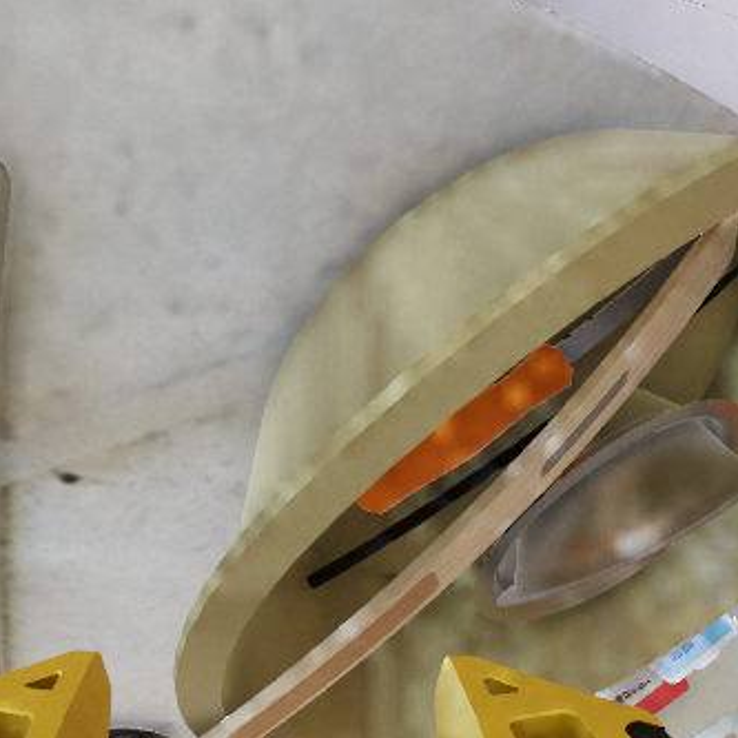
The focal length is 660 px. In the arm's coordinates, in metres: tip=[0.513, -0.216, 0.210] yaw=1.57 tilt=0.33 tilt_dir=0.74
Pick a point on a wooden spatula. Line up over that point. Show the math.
Wooden spatula: at (366, 634)
Where the gripper would land: (182, 277)
Offset right in the picture ~ 0.040 m
Offset up in the picture ~ -0.086 m
Picture right, in the arm's axes = (cos(yaw), sin(yaw)) = (cos(1.57), sin(1.57)) = (0.001, 1.000)
Picture up, in the arm's axes = (-sin(yaw), cos(yaw)) = (-1.000, 0.001)
Move = offset right * picture right + offset up * picture up = 0.040 * (0.001, 1.000) + (-0.086) * (-1.000, 0.001) = (0.086, 0.040) m
Goal = tip + move = (0.513, -0.216) + (0.086, 0.040) = (0.599, -0.176) m
Length of the move = sqrt(0.086**2 + 0.040**2) = 0.095 m
Lined up before the move (within 0.02 m)? 0.095 >= 0.02, so no
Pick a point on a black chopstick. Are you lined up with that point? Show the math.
Black chopstick: at (466, 482)
Where the gripper would land: (182, 277)
Offset right in the picture ~ 0.109 m
Offset up in the picture ~ -0.107 m
Picture right, in the arm's axes = (cos(yaw), sin(yaw)) = (cos(1.57), sin(1.57)) = (0.001, 1.000)
Picture up, in the arm's axes = (-sin(yaw), cos(yaw)) = (-1.000, 0.001)
Move = offset right * picture right + offset up * picture up = 0.109 * (0.001, 1.000) + (-0.107) * (-1.000, 0.001) = (0.107, 0.109) m
Goal = tip + move = (0.513, -0.216) + (0.107, 0.109) = (0.620, -0.107) m
Length of the move = sqrt(0.107**2 + 0.109**2) = 0.153 m
Lined up (within 0.02 m)? 0.153 >= 0.02, so no
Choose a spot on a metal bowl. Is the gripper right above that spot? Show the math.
Metal bowl: at (583, 524)
Where the gripper would land: (182, 277)
Offset right in the picture ~ 0.139 m
Offset up in the picture ~ -0.093 m
Picture right, in the arm's axes = (cos(yaw), sin(yaw)) = (cos(1.57), sin(1.57)) = (0.001, 1.000)
Picture up, in the arm's axes = (-sin(yaw), cos(yaw)) = (-1.000, 0.001)
Move = offset right * picture right + offset up * picture up = 0.139 * (0.001, 1.000) + (-0.093) * (-1.000, 0.001) = (0.093, 0.139) m
Goal = tip + move = (0.513, -0.216) + (0.093, 0.139) = (0.606, -0.077) m
Length of the move = sqrt(0.093**2 + 0.139**2) = 0.167 m
Lined up (within 0.02 m)? 0.167 >= 0.02, so no
